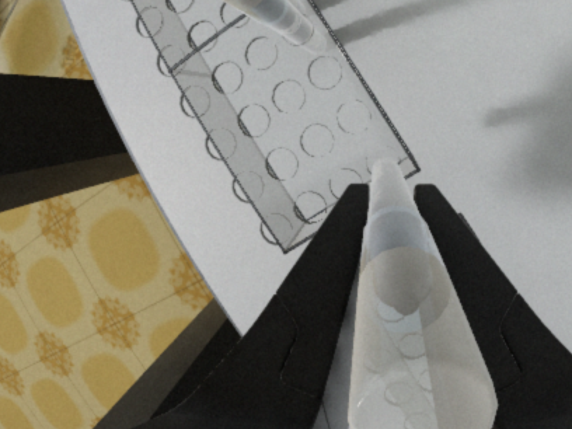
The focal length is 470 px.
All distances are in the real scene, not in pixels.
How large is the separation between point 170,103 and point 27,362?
4.749 feet

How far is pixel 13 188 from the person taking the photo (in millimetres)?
544

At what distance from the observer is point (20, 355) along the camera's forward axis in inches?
51.63

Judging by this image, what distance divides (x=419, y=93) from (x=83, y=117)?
61.2cm

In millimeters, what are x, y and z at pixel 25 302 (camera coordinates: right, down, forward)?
(-786, 276, 1247)

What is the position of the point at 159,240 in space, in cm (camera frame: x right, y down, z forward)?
(-30.2, 6.5, 108.5)

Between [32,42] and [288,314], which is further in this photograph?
[32,42]

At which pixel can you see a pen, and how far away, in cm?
(422, 421), 2.7 cm

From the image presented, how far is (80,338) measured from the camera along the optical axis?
1221mm

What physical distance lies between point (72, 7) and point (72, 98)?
0.489m

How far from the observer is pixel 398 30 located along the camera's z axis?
190mm

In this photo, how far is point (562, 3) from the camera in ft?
0.555

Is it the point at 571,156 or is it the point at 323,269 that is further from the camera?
the point at 571,156

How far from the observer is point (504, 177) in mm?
195

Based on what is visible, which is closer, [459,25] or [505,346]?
[505,346]

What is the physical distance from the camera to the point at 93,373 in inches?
48.87

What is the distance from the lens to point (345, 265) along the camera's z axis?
0.233 ft
